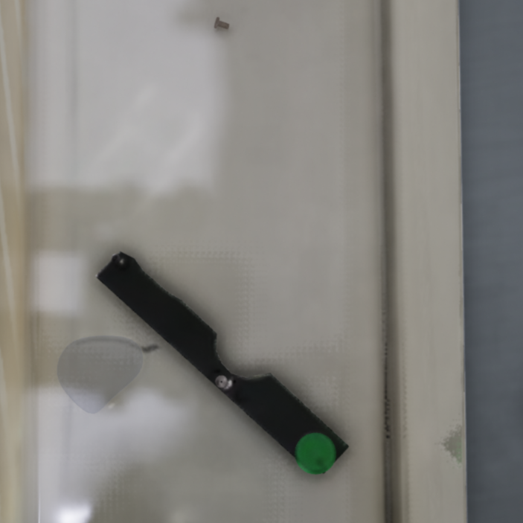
[request] Operator check: the point at <440, 297> left or right of TCP?
[reply] right
[request] How far do I shift left or right to line up with the translucent plastic pick at pixel <84, 359>, in millimetres? Leave out the unit. Positive means right.
[reply] -23
[request] I'm aiming for the black bracket at pixel <284, 419>: left or right from here?
[reply] right
[request] Along the hand's up/down axis, how far is the translucent plastic pick at pixel <84, 359> from the gripper's pointing line, in millimetres? Leave out the unit. Use signs: + is up.
[reply] -24
[request] find the forward offset of the black bracket at pixel <284, 419> from the fingertips along the tool axis
In millimetres, please. Leave out the unit.
[reply] 25
